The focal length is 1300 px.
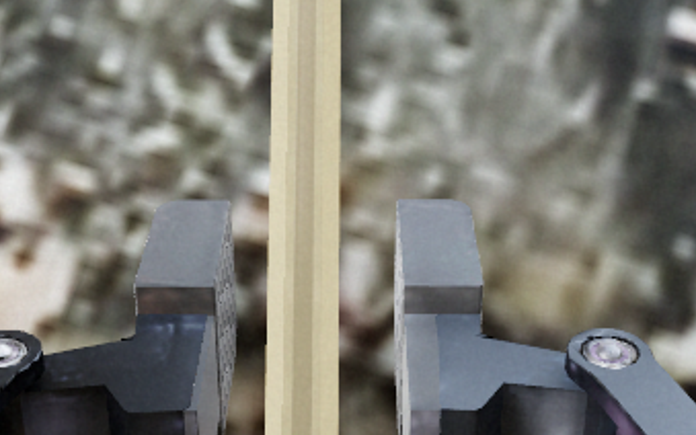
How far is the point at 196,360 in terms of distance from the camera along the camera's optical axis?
118 mm

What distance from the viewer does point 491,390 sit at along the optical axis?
0.374 feet

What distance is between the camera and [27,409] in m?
0.12

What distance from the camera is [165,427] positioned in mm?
112

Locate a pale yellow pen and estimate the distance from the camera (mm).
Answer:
(317, 152), 144 mm

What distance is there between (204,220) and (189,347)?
0.063 ft

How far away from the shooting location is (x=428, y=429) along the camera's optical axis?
11.3cm

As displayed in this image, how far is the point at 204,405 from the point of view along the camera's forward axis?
117 millimetres

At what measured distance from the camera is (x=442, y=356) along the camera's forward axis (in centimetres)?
11.9

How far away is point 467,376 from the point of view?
0.12 m

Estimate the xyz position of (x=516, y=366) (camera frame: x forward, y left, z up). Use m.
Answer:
(0.117, -0.015, -0.013)

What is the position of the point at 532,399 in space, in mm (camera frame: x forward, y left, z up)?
(116, -16, -16)
